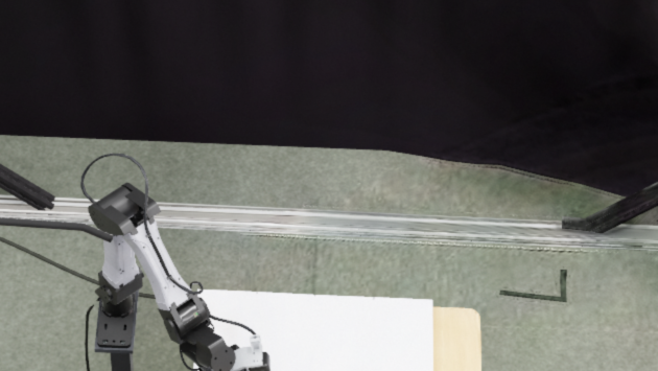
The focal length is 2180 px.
Question: Could you estimate how far pixel x=196, y=298 is from the camera in metres? No need to be exact. Format: JSON
Answer: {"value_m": 4.3}

Question: Okay, pixel x=205, y=139 versus pixel x=377, y=339: which one's closer to the camera? Format: JSON
Answer: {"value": "pixel x=377, y=339"}

Question: What is the distance between the camera and pixel x=631, y=136 in metres? No need to be exact. Format: JSON
Answer: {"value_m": 5.5}

